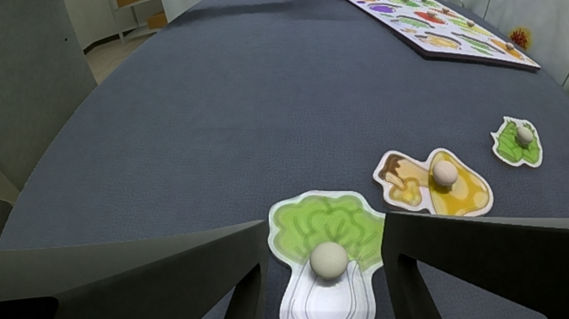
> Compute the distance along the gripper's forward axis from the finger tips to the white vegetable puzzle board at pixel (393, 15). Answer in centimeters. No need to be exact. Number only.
28
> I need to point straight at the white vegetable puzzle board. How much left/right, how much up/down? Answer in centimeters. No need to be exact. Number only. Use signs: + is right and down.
(+11, -17)
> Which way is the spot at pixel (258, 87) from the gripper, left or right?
left
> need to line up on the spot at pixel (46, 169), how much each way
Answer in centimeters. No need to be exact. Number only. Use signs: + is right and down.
(-21, -1)
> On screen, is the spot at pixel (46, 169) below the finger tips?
no
